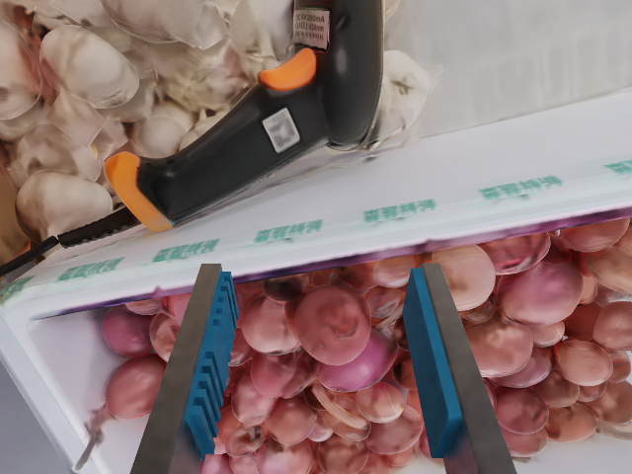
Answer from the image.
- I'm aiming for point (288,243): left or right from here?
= left
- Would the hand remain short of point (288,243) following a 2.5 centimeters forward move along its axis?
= Yes
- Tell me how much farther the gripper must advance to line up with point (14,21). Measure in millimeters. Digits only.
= 157
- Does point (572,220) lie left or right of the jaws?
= right
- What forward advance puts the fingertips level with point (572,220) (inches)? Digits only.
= 1.7
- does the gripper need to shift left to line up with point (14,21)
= Yes
